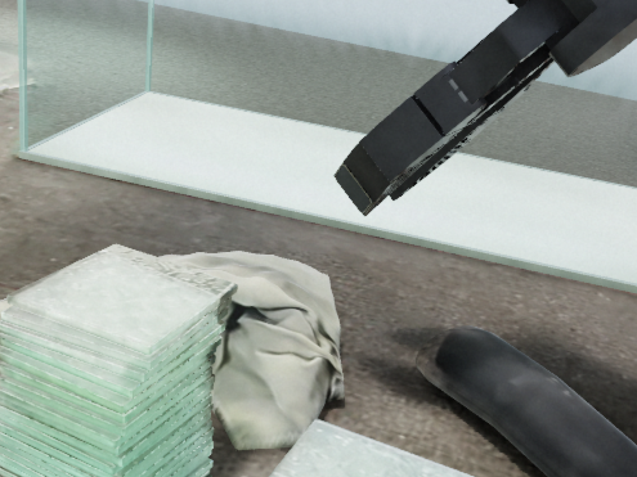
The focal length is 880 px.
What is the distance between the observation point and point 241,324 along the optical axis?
48.2 cm

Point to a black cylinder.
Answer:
(494, 369)

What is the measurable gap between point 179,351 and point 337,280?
27.7 centimetres

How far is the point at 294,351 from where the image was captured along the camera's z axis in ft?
1.543

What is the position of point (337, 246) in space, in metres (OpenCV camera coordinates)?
(0.015, 0.006, 0.679)

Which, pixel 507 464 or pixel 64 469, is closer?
pixel 64 469

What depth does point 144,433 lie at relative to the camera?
1.140ft

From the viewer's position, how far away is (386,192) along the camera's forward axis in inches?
17.10

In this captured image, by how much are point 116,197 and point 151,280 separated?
345 millimetres

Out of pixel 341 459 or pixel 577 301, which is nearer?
pixel 341 459

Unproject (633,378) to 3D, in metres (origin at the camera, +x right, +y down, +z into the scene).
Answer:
(0.199, 0.088, 0.549)

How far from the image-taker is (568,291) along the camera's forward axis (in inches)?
25.79

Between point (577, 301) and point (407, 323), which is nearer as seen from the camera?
point (407, 323)

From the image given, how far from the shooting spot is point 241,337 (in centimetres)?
47.8

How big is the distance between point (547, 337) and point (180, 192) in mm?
326

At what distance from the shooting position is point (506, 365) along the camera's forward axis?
469 mm

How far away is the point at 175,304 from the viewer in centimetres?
36.9

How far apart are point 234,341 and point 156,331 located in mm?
132
